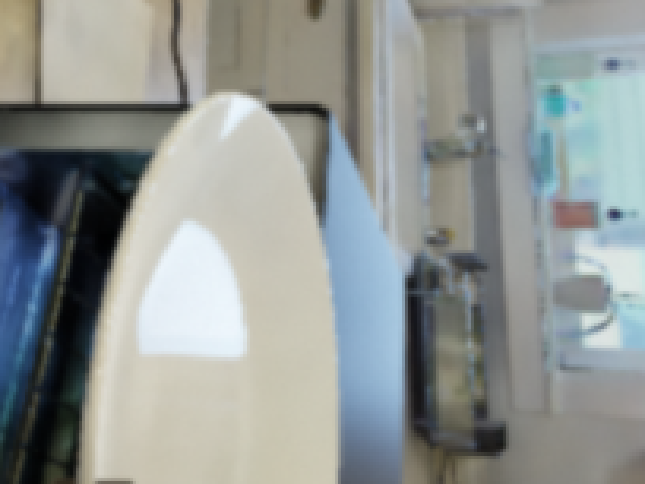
### Looking at this photo, what's the depth of the spot at [264, 368]? A rough figure will do.
approx. 28 centimeters

### Depth of the spot at [362, 387] from the viewer? A rough figure will do.
approx. 42 centimeters

### camera to the spot at [188, 355] distance pls
A rough figure will do.
approx. 22 centimeters

### Looking at this photo, is the spot at [7, 251] or the spot at [412, 162] farther from where the picture was taken?
the spot at [412, 162]

### The spot at [229, 450] — depth? A rough figure will do.
approx. 25 centimeters

### The spot at [159, 242] is how far from the camera? A rough figure will do.
approx. 20 centimeters

